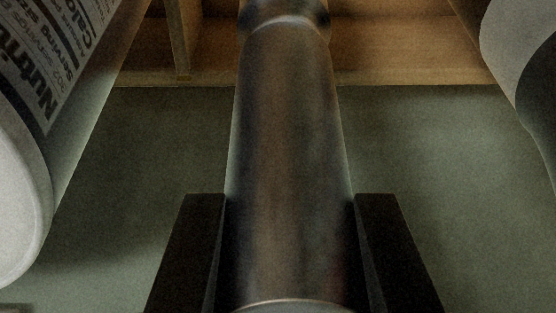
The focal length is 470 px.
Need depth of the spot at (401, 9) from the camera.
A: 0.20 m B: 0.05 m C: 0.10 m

A

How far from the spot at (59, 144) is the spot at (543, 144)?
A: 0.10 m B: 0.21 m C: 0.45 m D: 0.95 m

A

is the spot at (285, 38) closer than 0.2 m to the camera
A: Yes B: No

A

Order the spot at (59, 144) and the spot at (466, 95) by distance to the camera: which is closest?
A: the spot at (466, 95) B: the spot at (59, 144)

B

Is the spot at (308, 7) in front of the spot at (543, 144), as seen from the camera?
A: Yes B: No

B

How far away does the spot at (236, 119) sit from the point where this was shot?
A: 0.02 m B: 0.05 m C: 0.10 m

C

